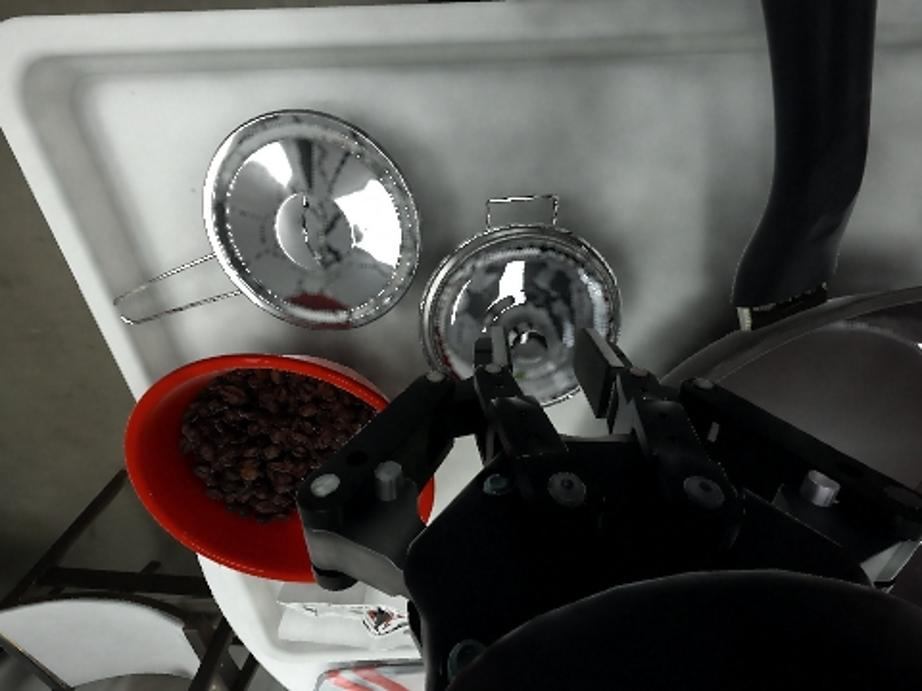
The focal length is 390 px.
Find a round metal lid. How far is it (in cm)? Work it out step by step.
Position in the image: (319, 189)
Edge pixels: (241, 291), (383, 149)
Size in pixels = sqrt((383 - 241)**2 + (291 - 149)**2) = 201 px
Physical size ~ 9.7 cm
Distance = focal length * physical size / size in pixels = 390 * 9.7 / 201 = 18.8 cm
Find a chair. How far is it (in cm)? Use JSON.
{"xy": [125, 619], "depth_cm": 90.2}
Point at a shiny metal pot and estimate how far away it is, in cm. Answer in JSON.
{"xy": [433, 281], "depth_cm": 18.4}
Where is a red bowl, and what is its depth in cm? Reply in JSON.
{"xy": [156, 463], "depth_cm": 21.4}
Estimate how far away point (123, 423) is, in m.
1.145
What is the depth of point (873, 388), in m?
0.252
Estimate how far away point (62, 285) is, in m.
0.965
